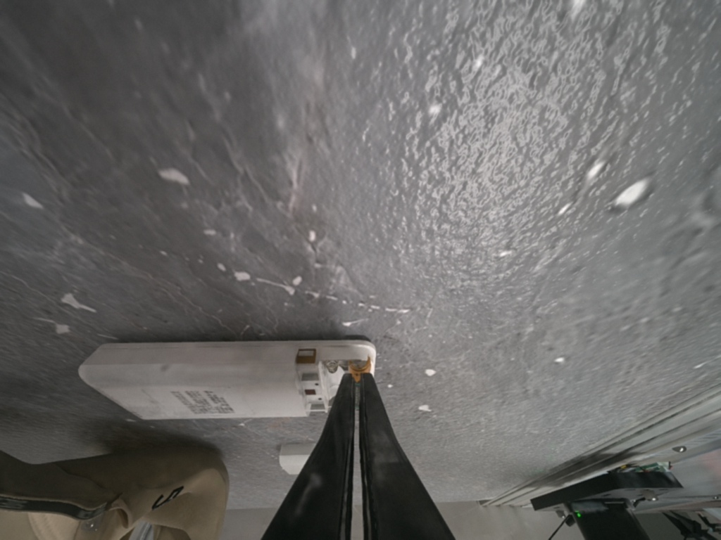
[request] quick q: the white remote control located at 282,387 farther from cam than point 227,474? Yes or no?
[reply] No.
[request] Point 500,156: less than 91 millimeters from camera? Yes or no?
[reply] Yes.
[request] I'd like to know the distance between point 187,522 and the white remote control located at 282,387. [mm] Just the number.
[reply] 192
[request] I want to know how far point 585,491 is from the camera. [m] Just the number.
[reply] 0.265
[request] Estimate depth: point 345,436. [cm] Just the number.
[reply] 6.2
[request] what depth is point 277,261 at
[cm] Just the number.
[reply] 8.1
